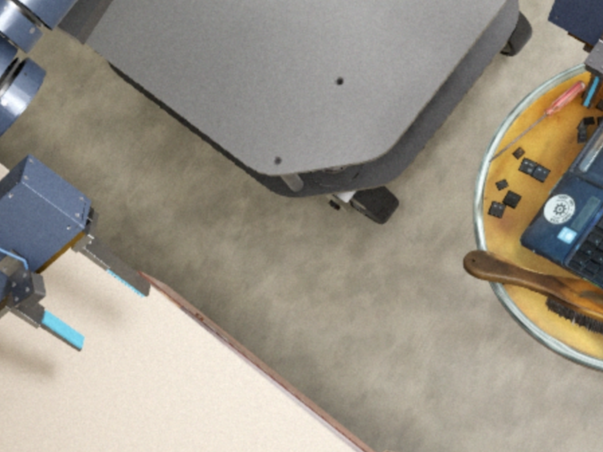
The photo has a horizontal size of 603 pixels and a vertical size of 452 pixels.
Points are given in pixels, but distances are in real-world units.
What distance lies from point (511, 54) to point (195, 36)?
549mm

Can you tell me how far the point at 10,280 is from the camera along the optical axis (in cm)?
133.1

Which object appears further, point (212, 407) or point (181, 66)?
point (181, 66)

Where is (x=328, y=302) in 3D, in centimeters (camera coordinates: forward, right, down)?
(237.0, 4.4, 12.5)

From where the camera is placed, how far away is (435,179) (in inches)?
93.70

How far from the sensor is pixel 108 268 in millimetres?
1337

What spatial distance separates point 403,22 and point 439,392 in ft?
2.046

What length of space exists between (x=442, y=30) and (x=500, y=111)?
0.414m

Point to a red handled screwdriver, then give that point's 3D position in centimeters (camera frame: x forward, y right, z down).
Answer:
(570, 93), at (178.0, 32.6, -16.1)

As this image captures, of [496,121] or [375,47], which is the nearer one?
[375,47]

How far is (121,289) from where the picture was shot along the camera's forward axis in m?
1.558

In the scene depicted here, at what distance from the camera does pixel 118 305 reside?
1.554 meters

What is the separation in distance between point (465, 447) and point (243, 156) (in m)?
0.617

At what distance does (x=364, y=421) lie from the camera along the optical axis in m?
2.318

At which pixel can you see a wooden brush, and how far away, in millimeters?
(595, 311), 1679 millimeters

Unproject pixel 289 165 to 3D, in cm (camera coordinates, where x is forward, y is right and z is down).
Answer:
(200.0, -1.7, -8.3)

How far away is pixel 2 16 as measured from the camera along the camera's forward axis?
1371mm

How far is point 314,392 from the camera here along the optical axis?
234.3 centimetres
